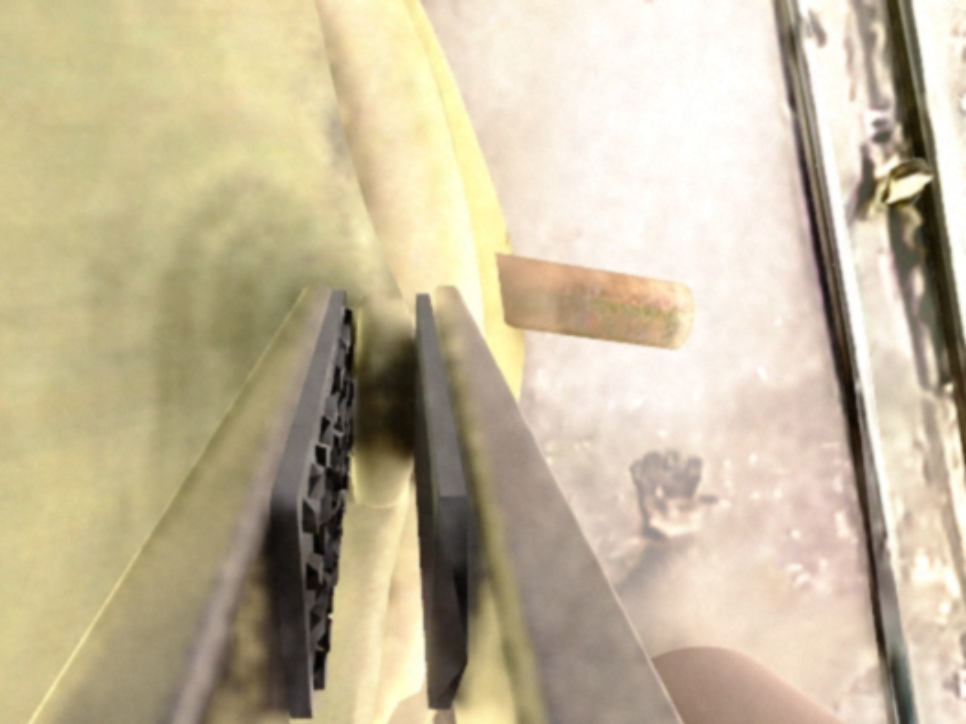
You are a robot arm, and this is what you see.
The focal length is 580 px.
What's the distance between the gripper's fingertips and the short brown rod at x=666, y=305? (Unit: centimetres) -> 13.2cm
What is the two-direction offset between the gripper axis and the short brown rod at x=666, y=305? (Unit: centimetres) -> right by 9.0cm, down by 2.4cm
